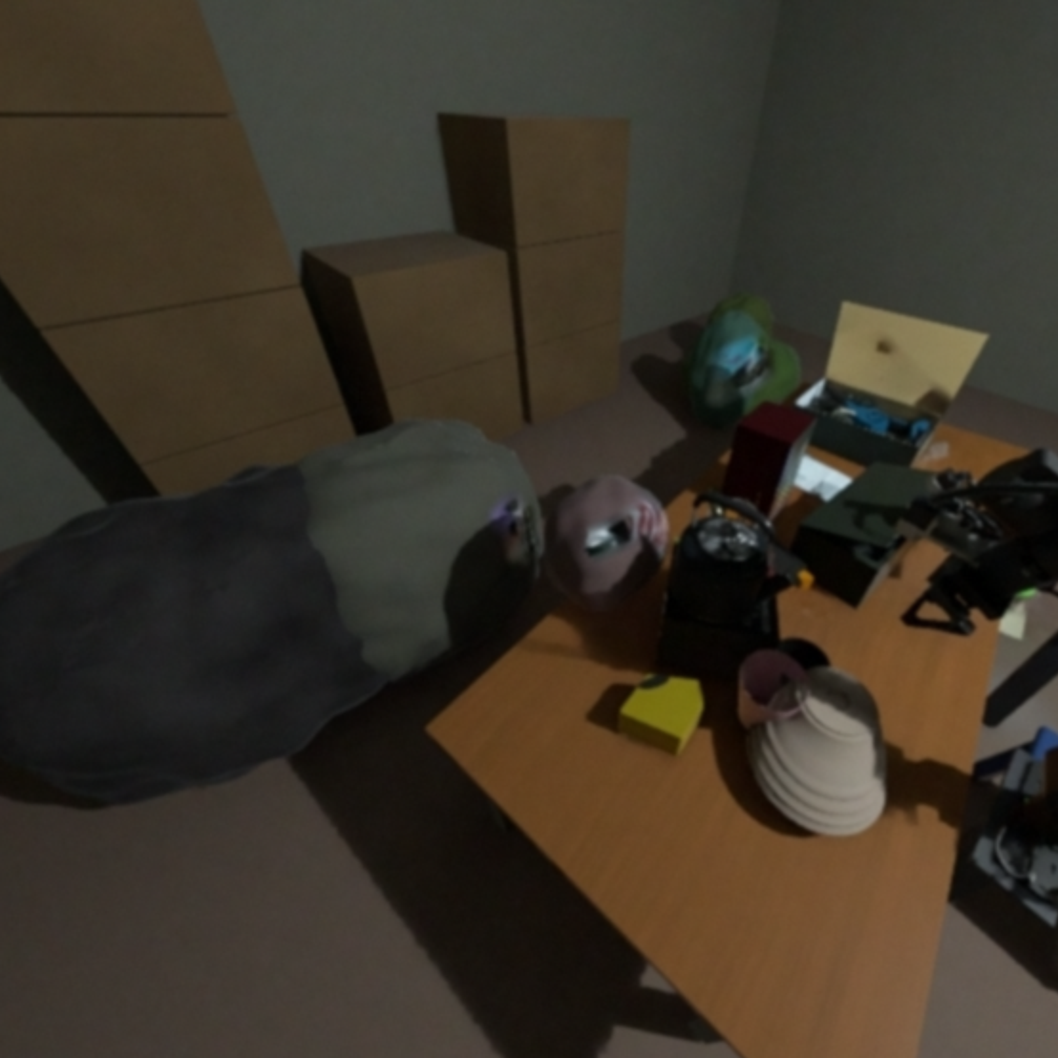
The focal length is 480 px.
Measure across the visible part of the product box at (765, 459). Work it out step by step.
Actual size ≈ 17.3 cm
Edge pixels: (731, 448), (797, 470)
Size in the image = √((797 − 731)² + (470 − 448)²) = 70 px
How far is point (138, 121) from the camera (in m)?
1.112
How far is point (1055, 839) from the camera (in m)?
0.644
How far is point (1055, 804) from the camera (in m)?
0.617
